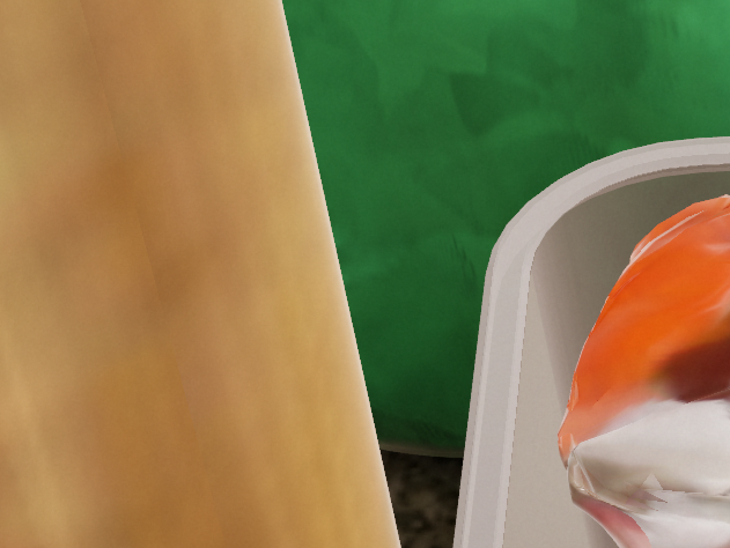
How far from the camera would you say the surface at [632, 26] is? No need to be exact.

90 cm

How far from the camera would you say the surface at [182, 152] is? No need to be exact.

52 cm

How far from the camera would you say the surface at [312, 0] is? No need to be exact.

96 cm

